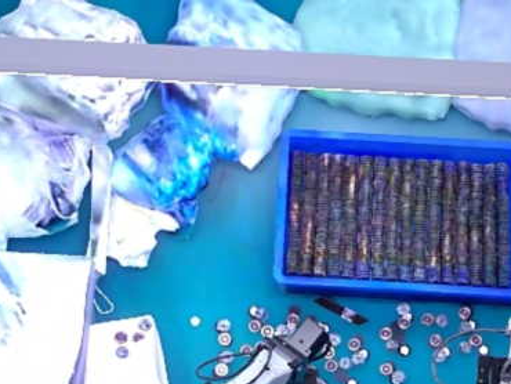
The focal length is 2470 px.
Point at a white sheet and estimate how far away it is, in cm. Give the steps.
Position in the image: (144, 365)
Edge pixels: (87, 365), (162, 355)
Apparent size = √((162 − 87)² + (365 − 355)²) = 76 px
Real size ≈ 13.9 cm
Depth = focal length × real size / apparent size = 2470 × 13.9 / 76 = 451.8 cm
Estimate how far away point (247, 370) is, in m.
4.144
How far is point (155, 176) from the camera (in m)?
4.580
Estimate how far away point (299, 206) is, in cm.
457.9
